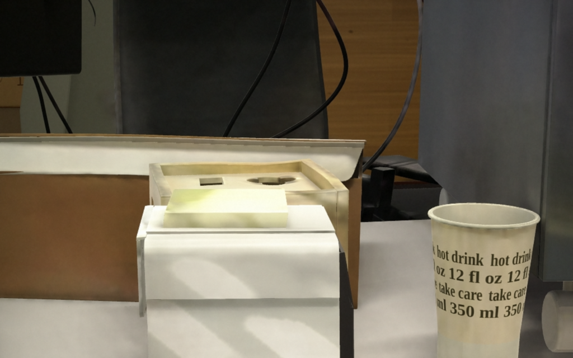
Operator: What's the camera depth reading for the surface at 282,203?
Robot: 0.681 m
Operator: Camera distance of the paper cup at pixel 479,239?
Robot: 0.763 m
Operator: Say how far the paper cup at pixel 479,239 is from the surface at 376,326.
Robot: 0.183 m
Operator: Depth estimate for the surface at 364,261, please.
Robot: 1.132 m
